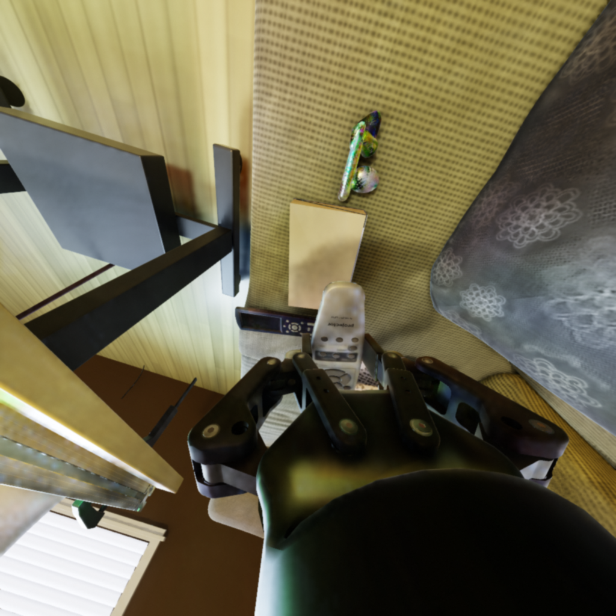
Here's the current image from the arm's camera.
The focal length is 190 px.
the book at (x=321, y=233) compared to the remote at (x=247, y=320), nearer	book
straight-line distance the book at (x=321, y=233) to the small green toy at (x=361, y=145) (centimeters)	10.2
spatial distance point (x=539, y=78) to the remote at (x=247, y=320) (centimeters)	49.5
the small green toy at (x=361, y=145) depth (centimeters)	20.7
